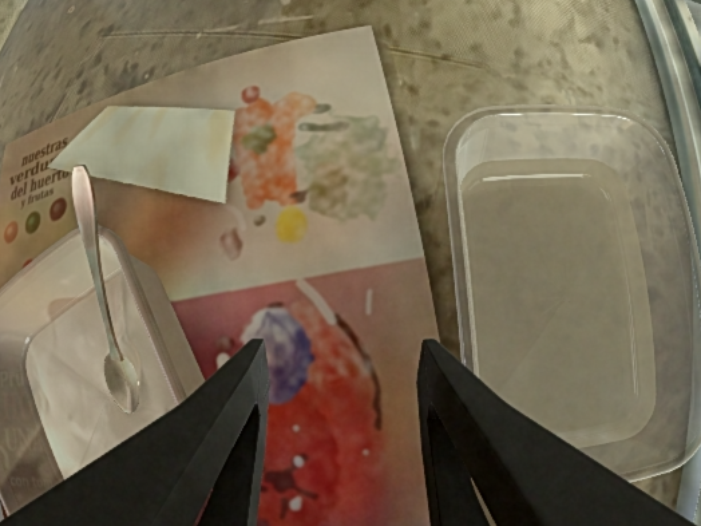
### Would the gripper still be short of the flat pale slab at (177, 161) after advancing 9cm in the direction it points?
yes

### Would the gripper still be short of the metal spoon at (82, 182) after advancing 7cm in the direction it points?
yes

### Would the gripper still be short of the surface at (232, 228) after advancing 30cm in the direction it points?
no

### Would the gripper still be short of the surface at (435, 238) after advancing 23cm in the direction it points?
no

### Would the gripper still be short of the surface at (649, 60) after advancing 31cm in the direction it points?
no

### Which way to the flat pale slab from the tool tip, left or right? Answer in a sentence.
With respect to the fingers, the flat pale slab is located on the left.

